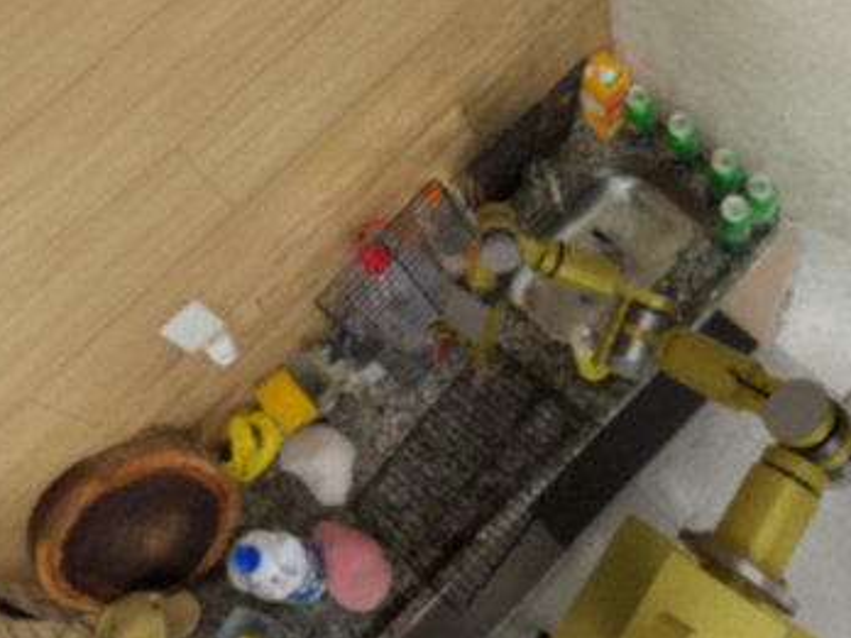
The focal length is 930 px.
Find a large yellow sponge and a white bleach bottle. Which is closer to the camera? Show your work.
Large yellow sponge: pixel (282, 387), depth ≈ 176.0 cm
White bleach bottle: pixel (277, 570), depth ≈ 152.4 cm
Compare the depths: 152.4 < 176.0
Closer: white bleach bottle
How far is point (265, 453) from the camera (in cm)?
178.4
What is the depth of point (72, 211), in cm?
116.8
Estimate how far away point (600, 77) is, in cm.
183.4
